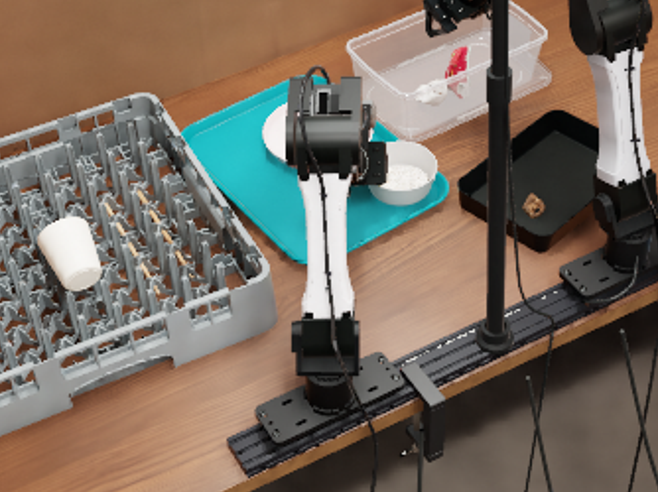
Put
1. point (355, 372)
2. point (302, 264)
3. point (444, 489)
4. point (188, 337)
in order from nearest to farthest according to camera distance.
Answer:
point (355, 372), point (188, 337), point (302, 264), point (444, 489)

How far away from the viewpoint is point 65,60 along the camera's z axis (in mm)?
2143

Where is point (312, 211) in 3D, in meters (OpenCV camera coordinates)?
(-0.021, -0.042, 1.597)

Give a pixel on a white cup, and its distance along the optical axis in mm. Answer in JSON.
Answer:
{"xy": [65, 246], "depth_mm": 1822}

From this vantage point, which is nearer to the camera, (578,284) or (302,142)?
(302,142)

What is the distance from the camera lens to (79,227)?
6.054 ft

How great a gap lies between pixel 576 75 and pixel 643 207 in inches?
20.88

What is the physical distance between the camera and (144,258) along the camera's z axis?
1964 mm

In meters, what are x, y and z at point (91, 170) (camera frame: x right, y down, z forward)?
(-0.391, -0.125, 2.139)

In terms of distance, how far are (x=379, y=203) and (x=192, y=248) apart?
318mm

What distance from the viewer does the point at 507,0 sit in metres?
1.422

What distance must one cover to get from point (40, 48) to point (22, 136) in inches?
5.86

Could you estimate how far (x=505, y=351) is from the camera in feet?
5.988

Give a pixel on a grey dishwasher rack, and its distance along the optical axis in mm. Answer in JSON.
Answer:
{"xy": [182, 343], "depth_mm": 1834}

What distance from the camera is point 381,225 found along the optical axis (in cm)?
204.2

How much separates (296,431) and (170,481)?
0.180 meters

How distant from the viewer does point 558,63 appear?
2329 millimetres

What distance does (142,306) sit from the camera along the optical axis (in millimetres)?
1911

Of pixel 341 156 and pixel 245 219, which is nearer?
pixel 341 156
